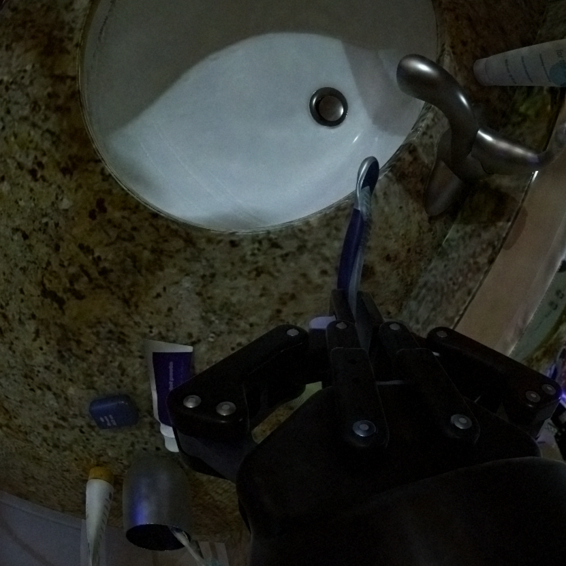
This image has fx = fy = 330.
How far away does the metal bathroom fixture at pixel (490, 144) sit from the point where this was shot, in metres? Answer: 0.244
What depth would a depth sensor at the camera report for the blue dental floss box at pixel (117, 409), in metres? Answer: 0.304
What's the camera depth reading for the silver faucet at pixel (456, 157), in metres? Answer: 0.285
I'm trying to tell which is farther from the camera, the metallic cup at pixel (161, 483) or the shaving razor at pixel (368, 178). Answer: metallic cup
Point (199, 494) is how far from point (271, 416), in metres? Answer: 0.189
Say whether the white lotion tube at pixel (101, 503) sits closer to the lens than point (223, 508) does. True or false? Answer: true
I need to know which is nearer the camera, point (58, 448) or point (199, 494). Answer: point (58, 448)
